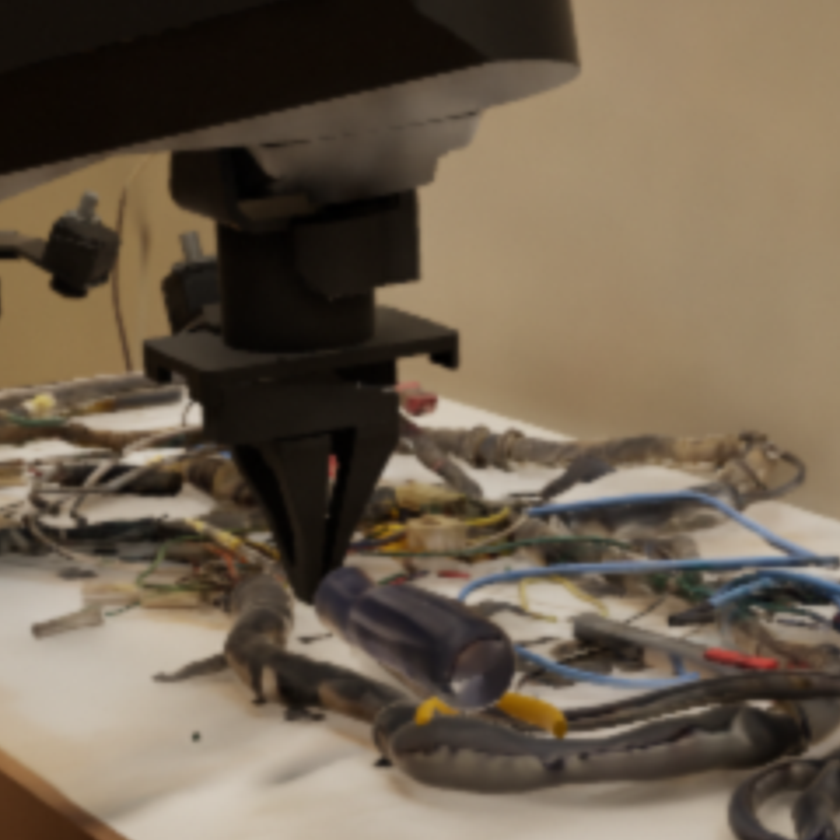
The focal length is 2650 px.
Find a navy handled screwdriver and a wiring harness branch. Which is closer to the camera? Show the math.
Navy handled screwdriver: pixel (407, 635), depth ≈ 89.9 cm
Wiring harness branch: pixel (502, 453), depth ≈ 150.6 cm
Compare the depths: 89.9 < 150.6
Answer: navy handled screwdriver
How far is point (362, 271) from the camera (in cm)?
93.2
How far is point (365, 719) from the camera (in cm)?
107.1
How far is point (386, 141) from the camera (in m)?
0.71
